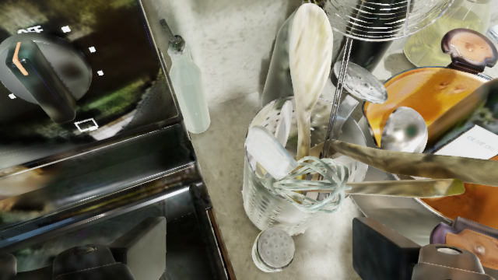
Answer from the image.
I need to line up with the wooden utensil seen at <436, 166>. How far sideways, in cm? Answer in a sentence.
I need to move sideways to line up with the wooden utensil seen at <436, 166>, and the move is 10.2 centimetres right.
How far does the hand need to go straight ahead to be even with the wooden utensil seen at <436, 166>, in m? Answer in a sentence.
Ignoring sideways offset, the wooden utensil seen at <436, 166> is ahead of the fingertips along the gripper's pointing direction by 0.035 metres.
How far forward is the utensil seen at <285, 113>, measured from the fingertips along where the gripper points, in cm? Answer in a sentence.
Only counting the approach direction, the utensil seen at <285, 113> is forward of the fingertip plane by 16.0 centimetres.
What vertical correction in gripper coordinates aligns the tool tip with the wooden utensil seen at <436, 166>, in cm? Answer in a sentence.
In the tool frame, the vertical correction needed to align with the wooden utensil seen at <436, 166> is 2.8 centimetres up.
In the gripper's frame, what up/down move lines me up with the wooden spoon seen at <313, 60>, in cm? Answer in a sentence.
The gripper's vertical error to the wooden spoon seen at <313, 60>, expressed in its own frame, is 10.8 centimetres up.
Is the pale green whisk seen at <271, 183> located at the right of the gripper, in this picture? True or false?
True
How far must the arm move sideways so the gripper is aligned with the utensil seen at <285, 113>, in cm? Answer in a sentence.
The lateral shift required before the jaws line up with the utensil seen at <285, 113> is 3.3 centimetres right.
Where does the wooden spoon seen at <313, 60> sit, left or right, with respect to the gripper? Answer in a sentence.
With the gripper as reference, the wooden spoon seen at <313, 60> sits to the right.
